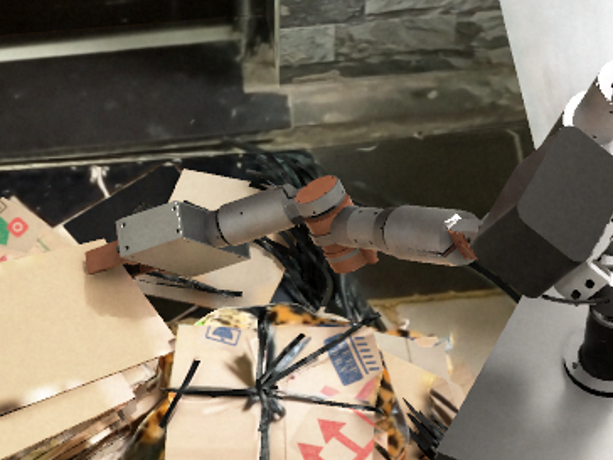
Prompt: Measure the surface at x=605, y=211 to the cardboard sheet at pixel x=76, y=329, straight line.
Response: Somewhere around 1.18 m.

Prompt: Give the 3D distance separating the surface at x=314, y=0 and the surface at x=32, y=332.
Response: About 0.55 m.

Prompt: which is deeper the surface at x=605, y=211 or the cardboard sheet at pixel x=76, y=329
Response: I'd go with the cardboard sheet at pixel x=76, y=329.

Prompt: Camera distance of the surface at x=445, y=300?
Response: Approximately 3.47 m.

